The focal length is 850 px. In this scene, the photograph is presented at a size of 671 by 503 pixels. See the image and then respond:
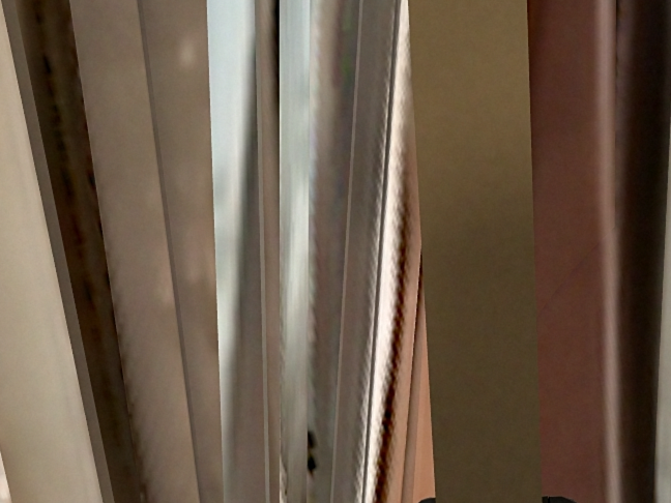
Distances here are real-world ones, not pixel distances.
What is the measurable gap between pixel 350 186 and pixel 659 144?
84 mm

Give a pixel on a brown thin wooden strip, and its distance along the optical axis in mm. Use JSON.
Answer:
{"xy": [493, 131], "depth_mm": 79}

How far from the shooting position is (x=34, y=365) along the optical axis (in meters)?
0.210

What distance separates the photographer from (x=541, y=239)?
221mm

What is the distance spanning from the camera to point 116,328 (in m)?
0.219

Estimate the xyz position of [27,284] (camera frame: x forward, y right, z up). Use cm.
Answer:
(20.5, -6.9, -0.7)

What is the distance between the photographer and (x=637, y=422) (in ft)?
0.757

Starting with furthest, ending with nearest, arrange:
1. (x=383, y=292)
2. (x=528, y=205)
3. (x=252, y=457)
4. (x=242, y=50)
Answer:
(x=383, y=292) → (x=252, y=457) → (x=242, y=50) → (x=528, y=205)

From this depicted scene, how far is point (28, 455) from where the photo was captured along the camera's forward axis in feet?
0.706

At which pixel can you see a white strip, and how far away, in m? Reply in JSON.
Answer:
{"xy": [240, 430], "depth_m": 0.189}

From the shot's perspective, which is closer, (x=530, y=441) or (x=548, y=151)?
(x=530, y=441)

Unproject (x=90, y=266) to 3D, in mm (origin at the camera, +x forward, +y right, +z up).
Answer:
(227, -61, -4)

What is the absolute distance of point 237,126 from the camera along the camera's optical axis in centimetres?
17.3

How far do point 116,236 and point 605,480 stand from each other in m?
0.147

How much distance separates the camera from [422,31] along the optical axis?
0.258 feet

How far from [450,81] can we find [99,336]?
0.564 ft

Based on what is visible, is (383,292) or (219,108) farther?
(383,292)

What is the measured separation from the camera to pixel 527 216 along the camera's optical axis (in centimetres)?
8.1
